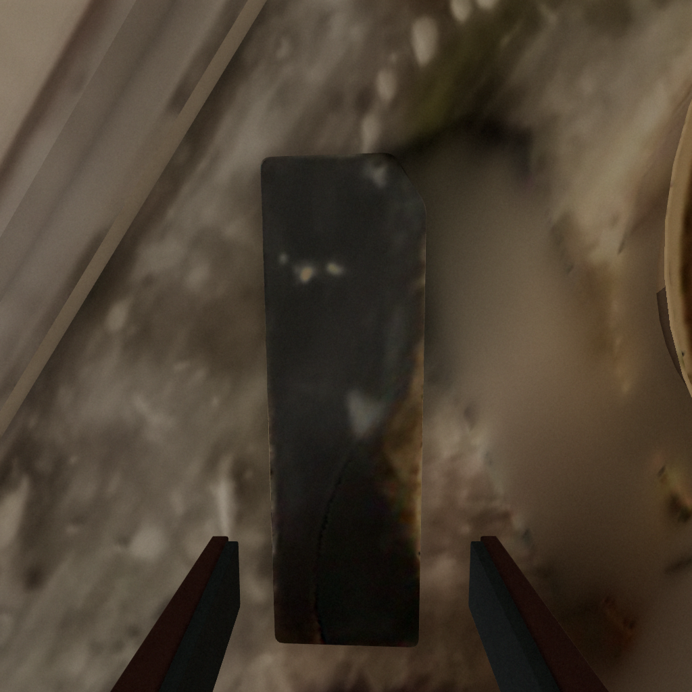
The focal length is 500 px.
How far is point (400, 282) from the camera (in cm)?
14.5
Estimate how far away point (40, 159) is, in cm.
12.5
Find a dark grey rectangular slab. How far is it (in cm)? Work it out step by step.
Pixel: (359, 561)
Endpoints: (342, 154), (357, 645)
Apparent size = √((357 − 342)² + (645 − 154)²) = 491 px
Physical size ≈ 15.1 cm
Depth = focal length × physical size ÷ apparent size = 500 × 15.1 ÷ 491 = 15.4 cm
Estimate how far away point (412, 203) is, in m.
0.141
